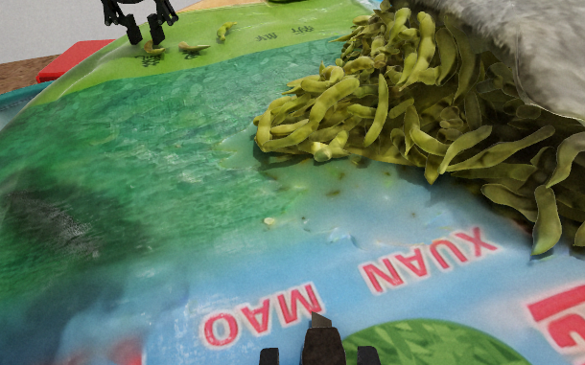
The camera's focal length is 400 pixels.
Query: Quick one: pixel 25,176 nearer the lens than pixel 510,327? Return a boolean.
Result: false
Query: Give the depth of pixel 337,46 relative to the camera. Report lengths in m.
Result: approx. 0.462 meters
Query: Quick one: pixel 265,21 or pixel 496,104, which is farther out from the camera?
Result: pixel 265,21
Query: How far off is pixel 554,344 from whoever took this picture in m?
Result: approx. 0.184 meters
Query: How far does the camera sit from pixel 373,243 in m?
Result: approx. 0.241 meters
Query: What distance separates pixel 554,344 from pixel 373,243 in m?
Result: approx. 0.100 meters
